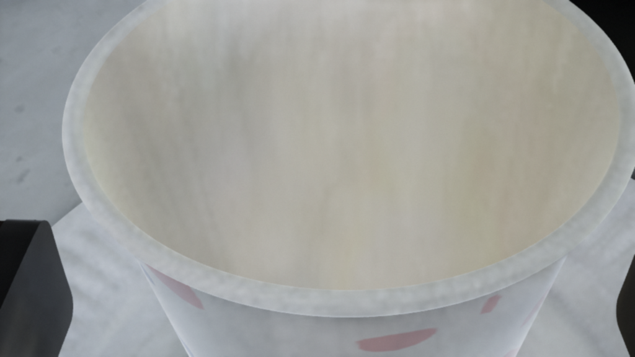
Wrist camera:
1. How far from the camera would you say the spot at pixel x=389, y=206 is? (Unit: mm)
Its depth is about 186 mm.
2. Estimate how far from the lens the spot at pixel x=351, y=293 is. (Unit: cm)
Somewhere near 8.6 cm.
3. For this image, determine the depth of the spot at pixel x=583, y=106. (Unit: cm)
Depth: 12.5 cm.
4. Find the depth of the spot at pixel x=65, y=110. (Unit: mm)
I'd estimate 113 mm.
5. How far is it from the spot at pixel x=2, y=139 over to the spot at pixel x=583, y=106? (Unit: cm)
approx 22.8 cm
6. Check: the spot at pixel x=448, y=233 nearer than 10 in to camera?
Yes.
